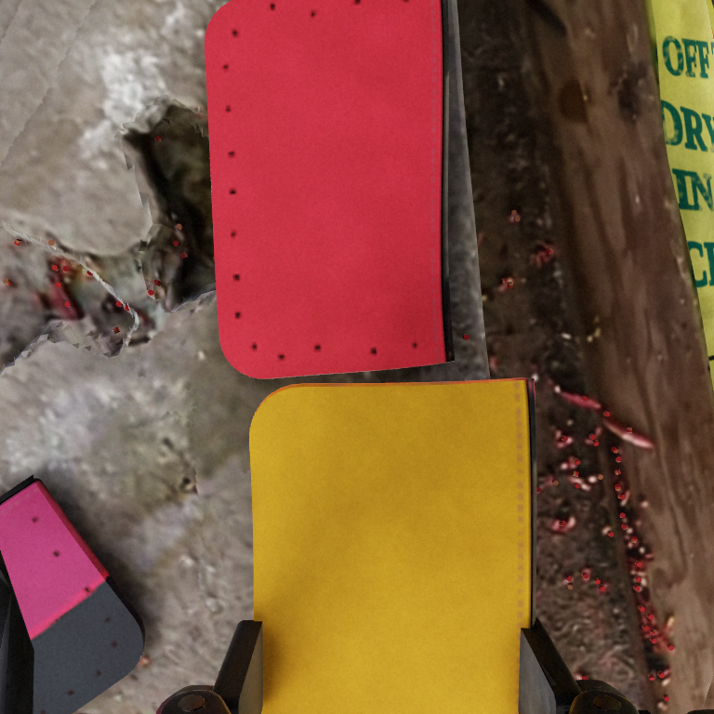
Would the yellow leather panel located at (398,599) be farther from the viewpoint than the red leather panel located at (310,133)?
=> no
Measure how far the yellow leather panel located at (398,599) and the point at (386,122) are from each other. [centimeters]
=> 13.3 centimetres
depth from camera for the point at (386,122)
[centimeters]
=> 19.5 centimetres
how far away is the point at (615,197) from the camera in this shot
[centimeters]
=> 23.5 centimetres
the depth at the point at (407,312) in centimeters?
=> 19.9 centimetres
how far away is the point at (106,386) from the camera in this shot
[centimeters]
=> 20.8 centimetres
